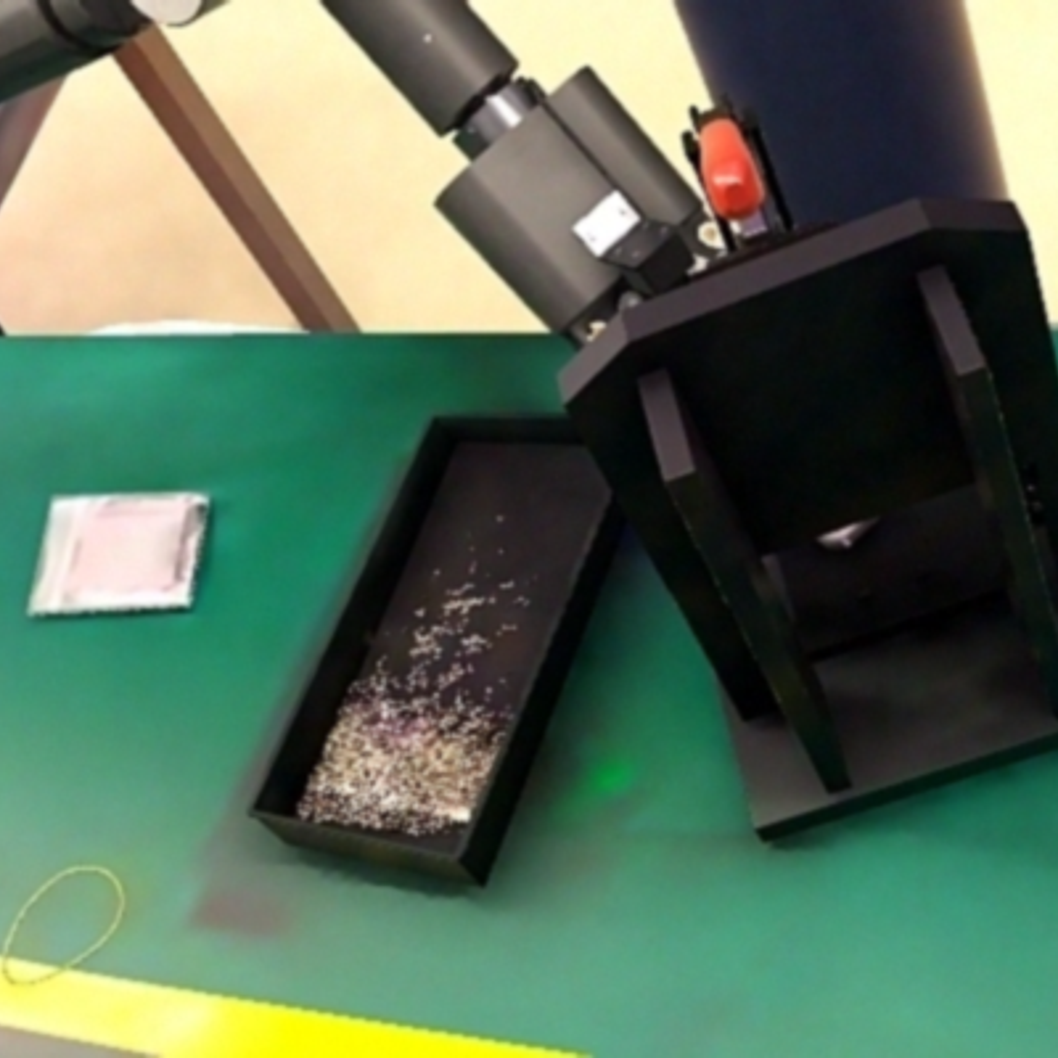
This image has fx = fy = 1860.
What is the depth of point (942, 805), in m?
0.776
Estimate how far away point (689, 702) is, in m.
0.849
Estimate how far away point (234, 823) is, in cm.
90.4
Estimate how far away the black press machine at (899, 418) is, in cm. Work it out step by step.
True size ≈ 16.2 cm
Endpoints: (621, 507), (1057, 368)
Size in pixels = √((1057 − 621)² + (507 − 368)²) = 458 px
Depth = focal length × true size ÷ size in pixels = 1860 × 16.2 ÷ 458 = 65.8 cm
